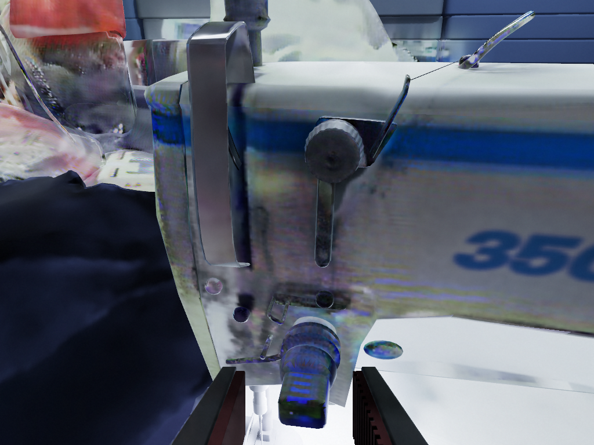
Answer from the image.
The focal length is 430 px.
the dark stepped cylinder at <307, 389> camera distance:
0.148 m
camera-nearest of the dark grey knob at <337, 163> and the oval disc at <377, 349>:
the dark grey knob
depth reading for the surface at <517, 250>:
0.145 m
